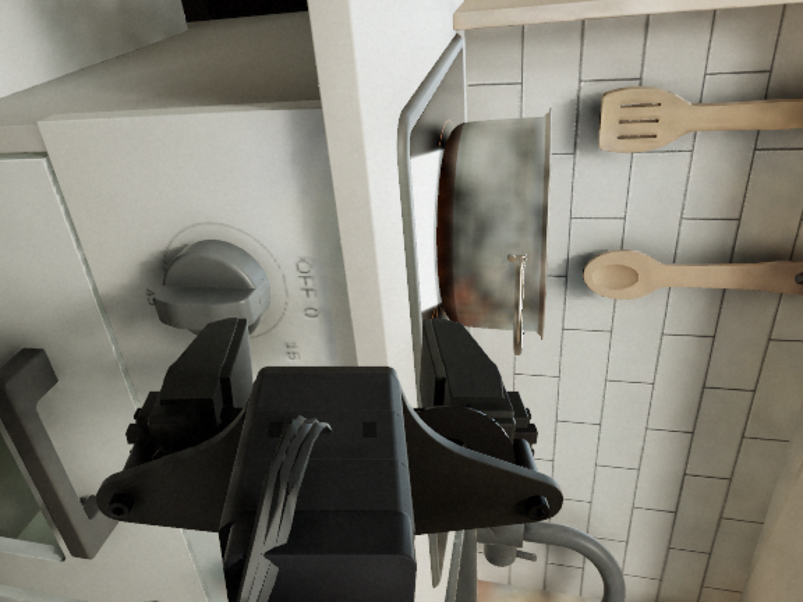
From one end to the other, the silver pot is roughly 10.5 cm.
Looking through the camera, the wooden spoon is about 46.5 cm away.
The camera is separated from the wooden slotted spatula by 40.6 cm.
The silver pot has a width of 5.2 cm.
